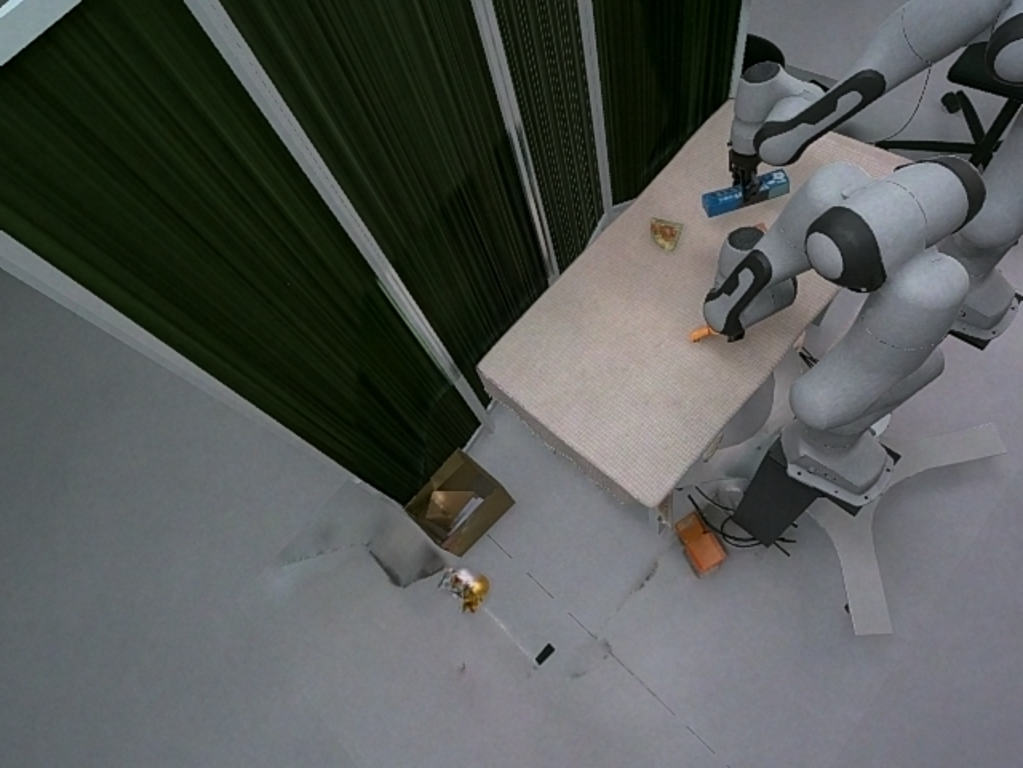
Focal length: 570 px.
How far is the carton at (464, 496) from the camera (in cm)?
198.2
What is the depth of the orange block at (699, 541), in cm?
177.2
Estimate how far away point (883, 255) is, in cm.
71.6
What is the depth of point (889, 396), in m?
0.940
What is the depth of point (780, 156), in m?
1.151
